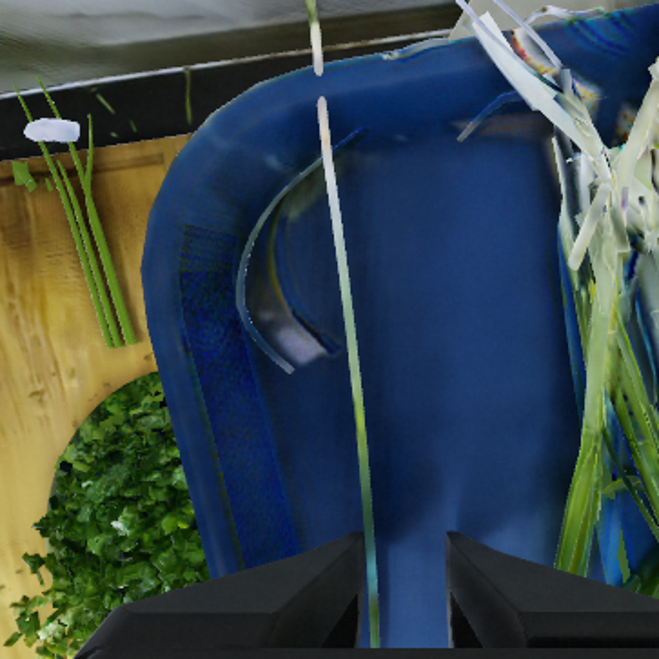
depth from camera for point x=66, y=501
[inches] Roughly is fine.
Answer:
14 inches
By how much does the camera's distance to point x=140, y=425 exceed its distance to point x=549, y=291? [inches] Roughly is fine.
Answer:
8 inches
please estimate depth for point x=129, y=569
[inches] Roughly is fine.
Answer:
14 inches
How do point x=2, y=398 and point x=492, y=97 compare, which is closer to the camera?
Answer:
Point x=492, y=97
